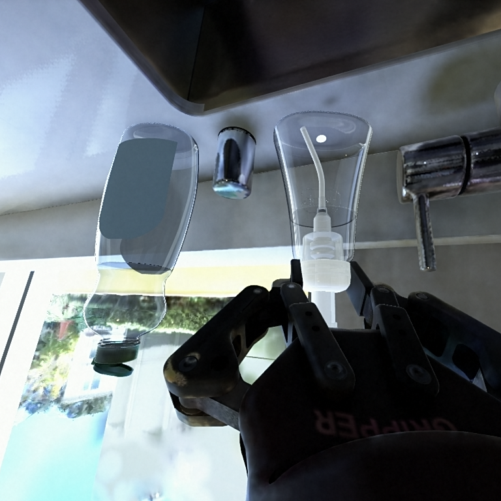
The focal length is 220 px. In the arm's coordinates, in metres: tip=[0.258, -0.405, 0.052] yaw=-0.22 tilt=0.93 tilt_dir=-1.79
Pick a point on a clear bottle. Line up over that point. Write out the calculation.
Clear bottle: pixel (321, 150)
Going straight down, the gripper lands at: (321, 266)
Gap right in the picture: about -0.006 m
Gap up in the picture: about 0.030 m
Picture right, in the arm's axes = (cos(yaw), sin(yaw)) = (cos(-0.22), sin(-0.22)) = (0.976, -0.218)
Picture up, in the arm's axes = (-sin(yaw), cos(yaw)) = (0.218, 0.976)
Move = gap right * picture right + gap up * picture up = -0.006 * (0.976, -0.218) + 0.030 * (0.218, 0.976) = (0.001, 0.031) m
New position = tip + move = (0.258, -0.405) + (0.001, 0.031) = (0.259, -0.374) m
Distance to move = sqrt(0.001^2 + 0.031^2) = 0.031 m
Lined up already (within 0.02 m)? 0.031 >= 0.02, so no
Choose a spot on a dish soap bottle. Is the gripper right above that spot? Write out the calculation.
Dish soap bottle: pixel (141, 237)
Going straight down, the gripper lands at: (321, 266)
Gap right in the picture: about -0.149 m
Gap up in the picture: about -0.012 m (as if seen from straight overhead; perspective puts the point's pixel above the landing spot)
Picture right, in the arm's axes = (cos(yaw), sin(yaw)) = (cos(-0.22), sin(-0.22)) = (0.976, -0.218)
Picture up, in the arm's axes = (-sin(yaw), cos(yaw)) = (0.218, 0.976)
Move = gap right * picture right + gap up * picture up = -0.149 * (0.976, -0.218) + (-0.012) * (0.218, 0.976) = (-0.148, 0.021) m
New position = tip + move = (0.258, -0.405) + (-0.148, 0.021) = (0.110, -0.384) m
Distance to move = sqrt((-0.148)^2 + 0.021^2) = 0.149 m
Lined up (within 0.02 m)? 0.149 >= 0.02, so no
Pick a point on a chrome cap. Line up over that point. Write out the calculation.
Chrome cap: pixel (229, 169)
Going straight down, the gripper lands at: (321, 266)
Gap right in the picture: about -0.084 m
Gap up in the picture: about -0.016 m (as if seen from straight overhead; perspective puts the point's pixel above the landing spot)
Picture right, in the arm's axes = (cos(yaw), sin(yaw)) = (cos(-0.22), sin(-0.22)) = (0.976, -0.218)
Picture up, in the arm's axes = (-sin(yaw), cos(yaw)) = (0.218, 0.976)
Move = gap right * picture right + gap up * picture up = -0.084 * (0.976, -0.218) + (-0.016) * (0.218, 0.976) = (-0.085, 0.003) m
New position = tip + move = (0.258, -0.405) + (-0.085, 0.003) = (0.173, -0.402) m
Distance to move = sqrt((-0.085)^2 + 0.003^2) = 0.085 m
Lined up already (within 0.02 m)? 0.085 >= 0.02, so no
